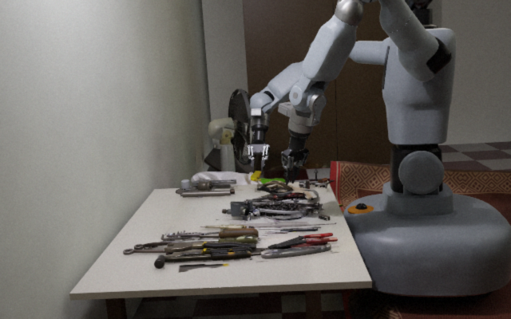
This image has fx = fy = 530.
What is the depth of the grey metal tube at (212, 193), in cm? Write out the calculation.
Physical size ≈ 18.8 cm
Opposite edges: (182, 195), (230, 193)
Size in the image = sqrt((230 - 182)^2 + (195 - 193)^2) = 48 px
Depth = focal length * physical size / size in the image = 530 * 18.8 / 48 = 207.6 cm
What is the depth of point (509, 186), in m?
2.96
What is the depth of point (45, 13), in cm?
125.3
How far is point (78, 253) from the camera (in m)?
1.38
